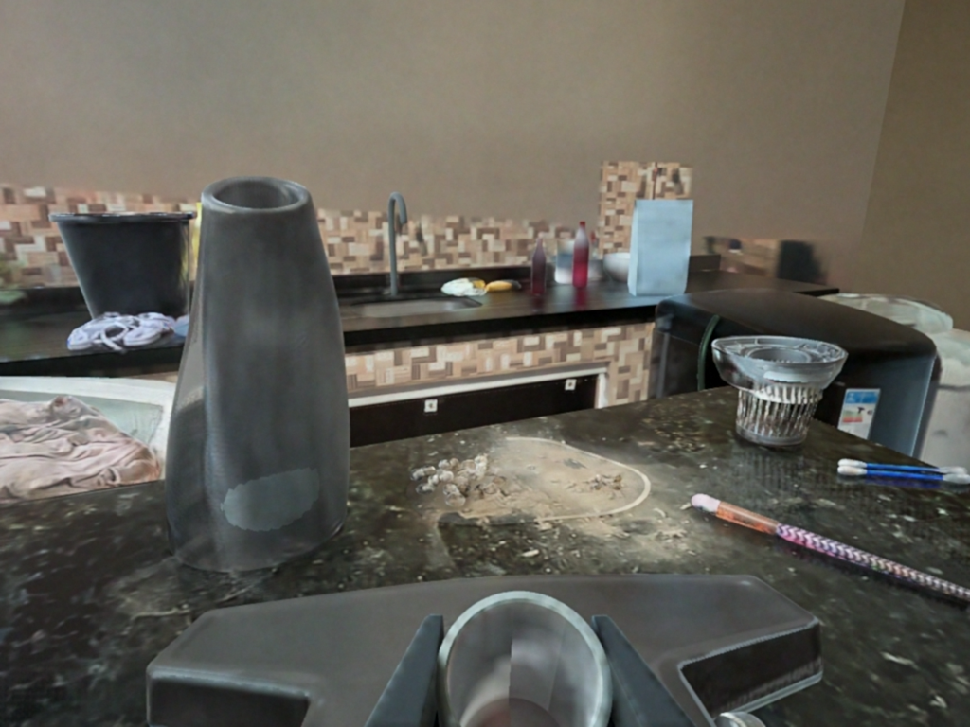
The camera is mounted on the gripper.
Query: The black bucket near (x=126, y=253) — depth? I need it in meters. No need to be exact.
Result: 1.23 m.
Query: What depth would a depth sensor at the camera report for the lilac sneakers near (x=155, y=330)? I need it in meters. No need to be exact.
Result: 1.19 m.
